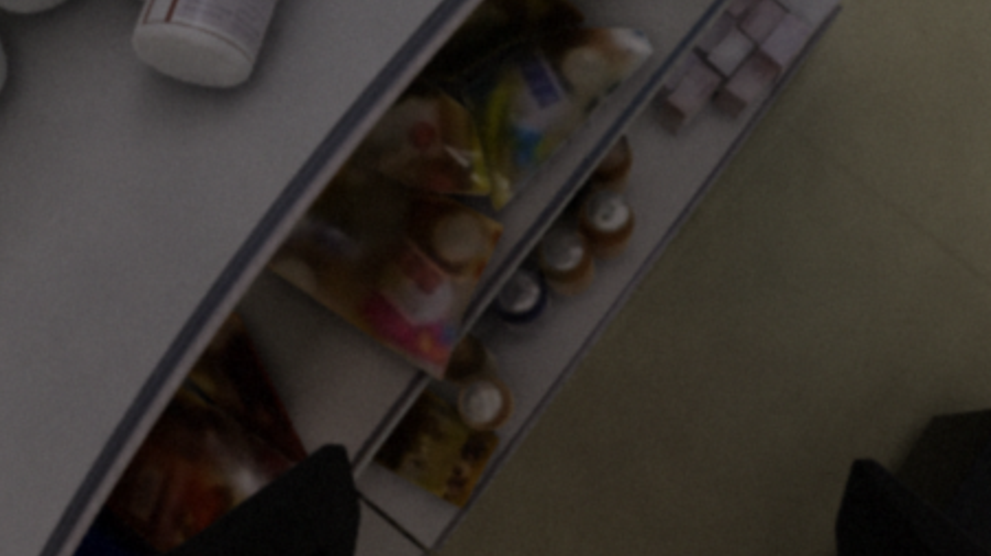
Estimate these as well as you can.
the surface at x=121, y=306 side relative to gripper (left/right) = left
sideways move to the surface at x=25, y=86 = left: 0.25 m
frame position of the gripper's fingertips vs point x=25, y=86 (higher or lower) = lower
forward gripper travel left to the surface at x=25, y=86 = 0.21 m
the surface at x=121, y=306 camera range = 0.27 m
